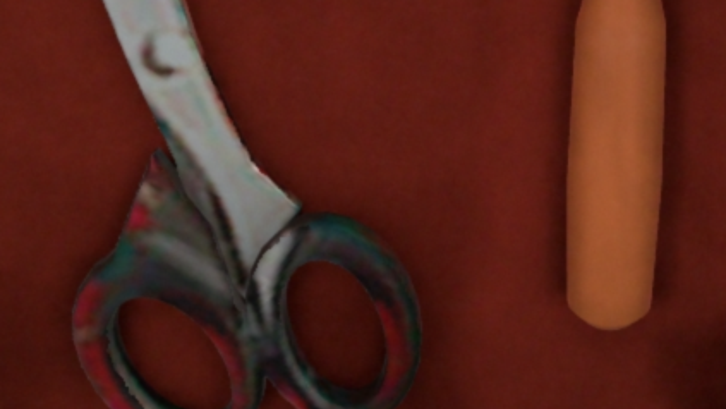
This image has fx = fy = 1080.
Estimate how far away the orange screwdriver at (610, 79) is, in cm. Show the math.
Real size ≈ 1.5 cm
Opposite edges: (573, 78), (664, 81)
Size in pixels = √((664 − 573)² + (81 − 78)²) = 91 px
Distance from the camera = focal length × real size / size in pixels = 1080 × 1.5 / 91 = 17.8 cm
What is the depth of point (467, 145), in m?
0.200
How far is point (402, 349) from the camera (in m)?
0.211
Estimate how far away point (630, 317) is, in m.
0.200
